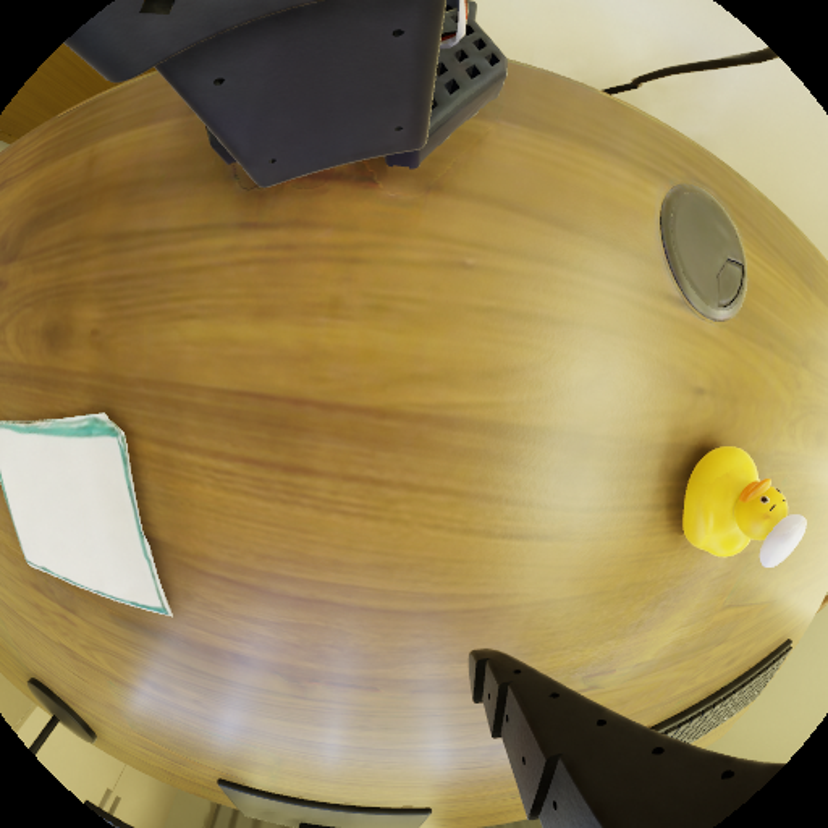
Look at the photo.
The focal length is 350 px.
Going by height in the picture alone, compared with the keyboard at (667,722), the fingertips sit higher.
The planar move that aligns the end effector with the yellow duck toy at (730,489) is 14.3 cm right and 2.4 cm up.
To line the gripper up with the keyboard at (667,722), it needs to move 25.3 cm right.
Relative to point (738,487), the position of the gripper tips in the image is lower.
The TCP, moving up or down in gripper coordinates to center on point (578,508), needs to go 2.1 cm up.
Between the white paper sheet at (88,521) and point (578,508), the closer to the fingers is point (578,508).
